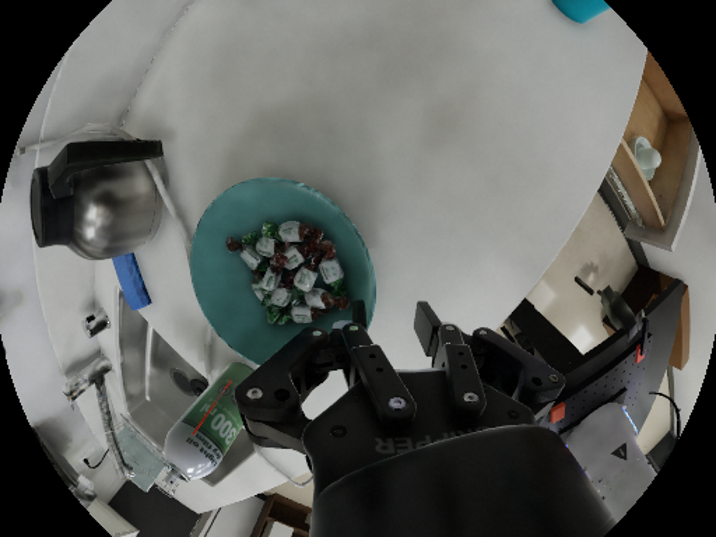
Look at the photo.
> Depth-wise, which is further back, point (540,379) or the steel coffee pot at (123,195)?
steel coffee pot at (123,195)
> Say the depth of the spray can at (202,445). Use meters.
0.173
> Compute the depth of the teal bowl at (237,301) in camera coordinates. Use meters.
0.247
